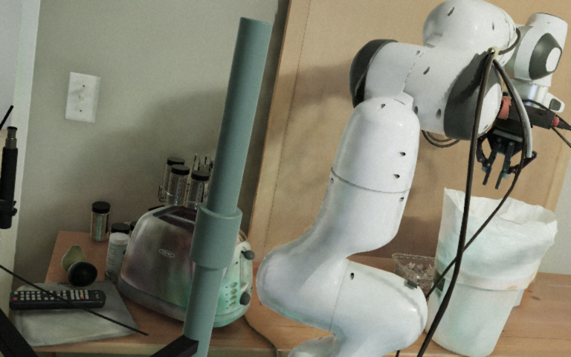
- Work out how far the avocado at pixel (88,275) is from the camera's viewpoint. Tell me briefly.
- The depth of the avocado at pixel (88,275) is 115.8 cm.
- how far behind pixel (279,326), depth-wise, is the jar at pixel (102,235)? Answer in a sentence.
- The depth gap between pixel (279,326) and the farther jar at pixel (102,235) is 20.7 cm.
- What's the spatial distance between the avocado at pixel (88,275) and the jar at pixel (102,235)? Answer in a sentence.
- The avocado at pixel (88,275) and the jar at pixel (102,235) are 28.0 cm apart.
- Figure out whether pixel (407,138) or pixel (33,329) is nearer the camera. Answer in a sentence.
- Measured from the camera, the closer of pixel (33,329) and pixel (407,138) is pixel (407,138).
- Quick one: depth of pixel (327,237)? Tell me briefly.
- The depth at pixel (327,237) is 78.8 cm.
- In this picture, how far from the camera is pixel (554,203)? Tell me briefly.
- The distance between the lens and pixel (554,203) is 171.1 cm.
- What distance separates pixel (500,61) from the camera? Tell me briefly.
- Pixel (500,61) appears at a camera distance of 87.1 cm.
